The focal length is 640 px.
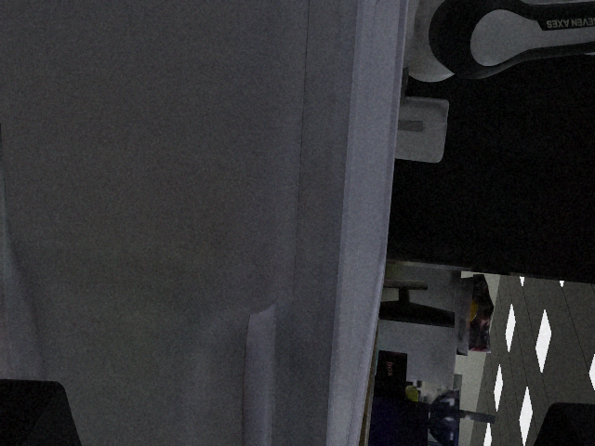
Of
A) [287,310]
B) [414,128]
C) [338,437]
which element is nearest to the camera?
[287,310]

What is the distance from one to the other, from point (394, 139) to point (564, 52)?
44.2 cm

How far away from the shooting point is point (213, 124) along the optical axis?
14.5 centimetres

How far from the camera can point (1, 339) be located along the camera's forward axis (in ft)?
0.554

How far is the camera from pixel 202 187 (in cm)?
14.9

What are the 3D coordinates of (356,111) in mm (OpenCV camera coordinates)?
(13, -25, 142)

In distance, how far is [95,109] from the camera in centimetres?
14.9

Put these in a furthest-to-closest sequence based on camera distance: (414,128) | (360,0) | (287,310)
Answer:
(414,128) > (287,310) > (360,0)

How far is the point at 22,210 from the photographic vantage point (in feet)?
0.527

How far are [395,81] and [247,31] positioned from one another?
284 mm

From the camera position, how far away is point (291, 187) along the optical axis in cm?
14.5

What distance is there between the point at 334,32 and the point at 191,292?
0.240 feet

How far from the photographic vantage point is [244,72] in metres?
0.140

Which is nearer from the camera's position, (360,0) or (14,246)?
(360,0)

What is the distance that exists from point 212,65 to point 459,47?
618 mm

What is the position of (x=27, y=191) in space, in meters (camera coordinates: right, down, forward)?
(-0.067, -0.008, 0.159)

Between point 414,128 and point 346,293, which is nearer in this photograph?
point 346,293

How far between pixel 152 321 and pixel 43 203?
42 mm

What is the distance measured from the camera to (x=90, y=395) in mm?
188

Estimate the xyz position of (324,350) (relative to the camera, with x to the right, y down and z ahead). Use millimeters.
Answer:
(7, 30, 151)

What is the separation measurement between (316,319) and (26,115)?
85 millimetres

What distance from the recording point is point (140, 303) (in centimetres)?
17.0

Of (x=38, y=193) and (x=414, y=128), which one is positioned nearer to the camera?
(x=38, y=193)
